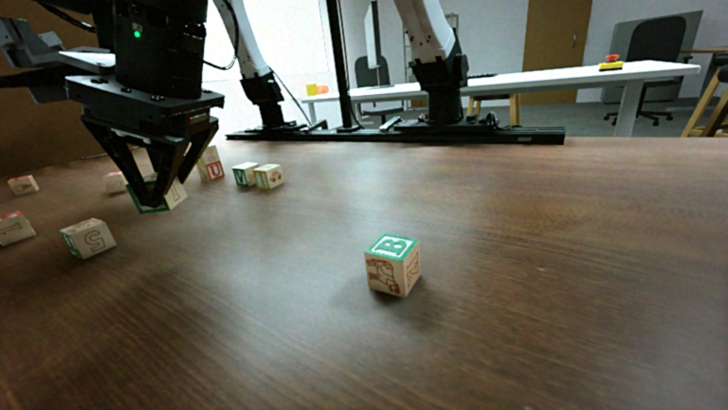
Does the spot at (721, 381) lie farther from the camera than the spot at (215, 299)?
No.
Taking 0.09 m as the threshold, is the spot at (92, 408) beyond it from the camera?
Yes.
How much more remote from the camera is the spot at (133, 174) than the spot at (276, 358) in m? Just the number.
0.080
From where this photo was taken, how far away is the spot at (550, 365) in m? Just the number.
0.146
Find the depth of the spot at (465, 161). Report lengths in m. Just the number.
0.464
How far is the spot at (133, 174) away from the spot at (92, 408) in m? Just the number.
0.170
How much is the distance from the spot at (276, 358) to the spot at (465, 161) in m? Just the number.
0.395
